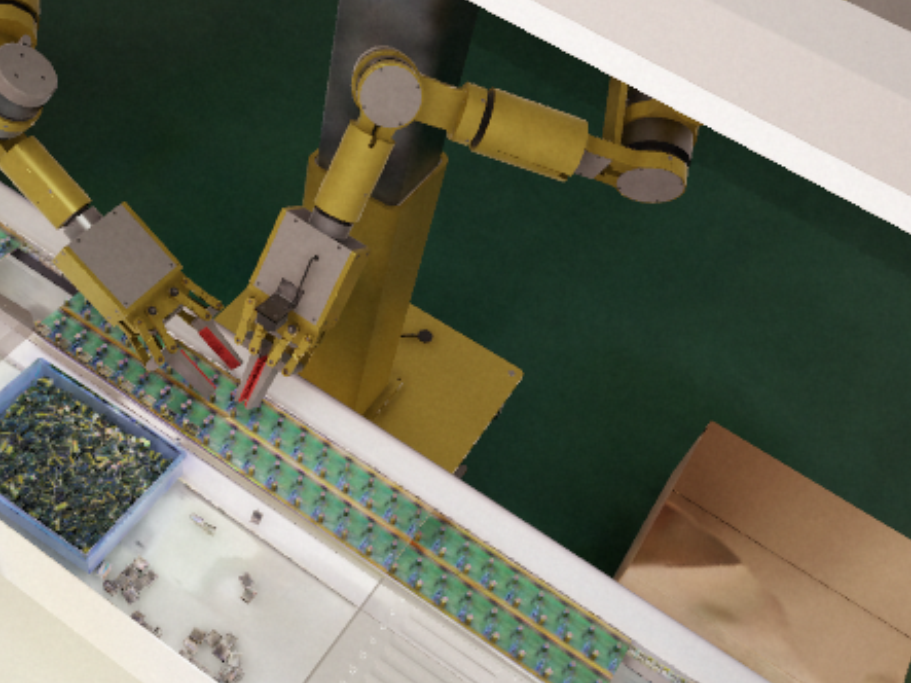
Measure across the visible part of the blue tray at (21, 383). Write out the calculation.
Actual span: about 15.0 cm
Edges: (14, 522), (102, 397)
Span in pixels = sqrt((102 - 14)^2 + (522 - 397)^2) = 153 px
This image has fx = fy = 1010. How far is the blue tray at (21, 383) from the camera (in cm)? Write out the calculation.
Depth = focal length * actual span / span in pixels = 1010 * 15.0 / 153 = 99.0 cm
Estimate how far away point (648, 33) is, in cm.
42.0
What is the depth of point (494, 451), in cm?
204.7
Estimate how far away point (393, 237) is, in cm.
130.7
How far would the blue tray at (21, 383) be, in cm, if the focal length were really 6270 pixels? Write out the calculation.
Depth = focal length * actual span / span in pixels = 6270 * 15.0 / 153 = 614.7 cm
